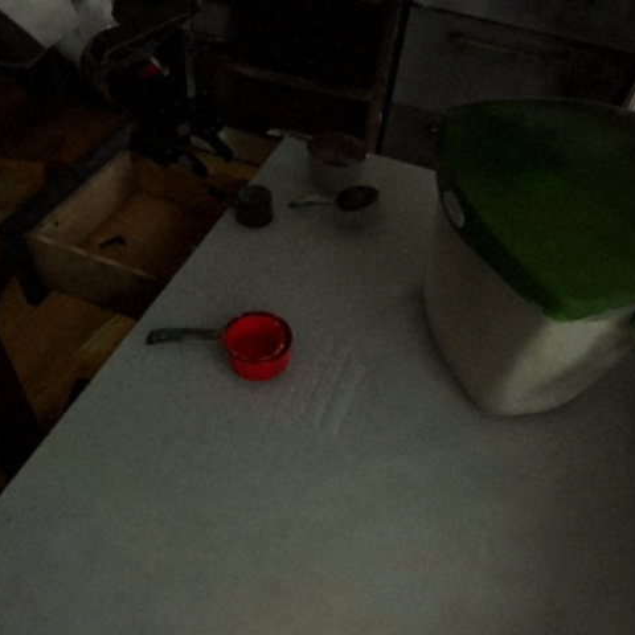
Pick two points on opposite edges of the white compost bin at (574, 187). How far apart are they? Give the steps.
True size ≈ 26.3 cm
Edges: (603, 103), (603, 372)
Apparent size = 372 - 103 = 269 px
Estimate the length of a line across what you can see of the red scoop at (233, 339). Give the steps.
True size ≈ 13.5 cm
Edges: (155, 339), (284, 339)
Apparent size = 284 - 155 = 129 px
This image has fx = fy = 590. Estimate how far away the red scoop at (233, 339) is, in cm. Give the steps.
Depth = focal length × true size / apparent size = 590 × 13.5 / 129 = 61.7 cm
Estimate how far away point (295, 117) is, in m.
2.11
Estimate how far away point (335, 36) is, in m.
1.86
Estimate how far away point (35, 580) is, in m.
0.48
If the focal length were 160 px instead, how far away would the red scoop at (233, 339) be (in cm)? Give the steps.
Depth = focal length × true size / apparent size = 160 × 13.5 / 129 = 16.7 cm
